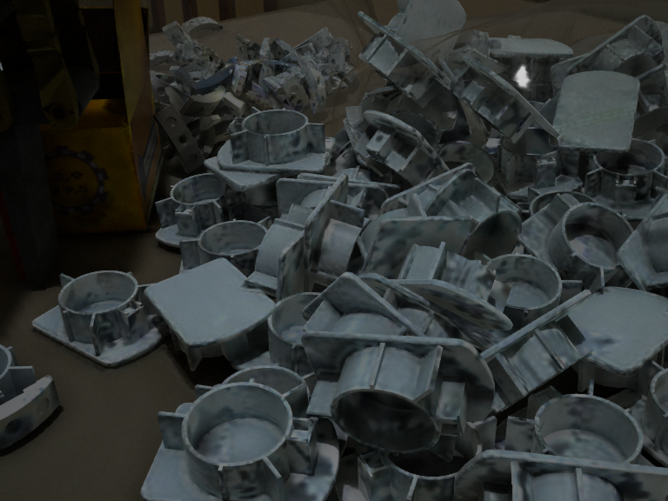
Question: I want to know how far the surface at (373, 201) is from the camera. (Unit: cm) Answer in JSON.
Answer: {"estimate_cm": 26.6}

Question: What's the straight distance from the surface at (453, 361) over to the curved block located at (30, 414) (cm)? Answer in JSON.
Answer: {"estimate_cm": 11.6}

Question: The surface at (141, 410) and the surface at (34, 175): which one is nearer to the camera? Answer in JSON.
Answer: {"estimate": "surface at (141, 410)"}

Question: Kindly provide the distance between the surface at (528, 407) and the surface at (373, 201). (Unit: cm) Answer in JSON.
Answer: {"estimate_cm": 9.8}

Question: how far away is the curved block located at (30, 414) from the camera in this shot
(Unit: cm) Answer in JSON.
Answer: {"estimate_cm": 20.4}

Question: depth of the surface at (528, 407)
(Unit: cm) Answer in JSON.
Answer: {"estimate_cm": 19.6}

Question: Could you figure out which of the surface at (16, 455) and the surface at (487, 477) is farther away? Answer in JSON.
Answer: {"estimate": "surface at (16, 455)"}

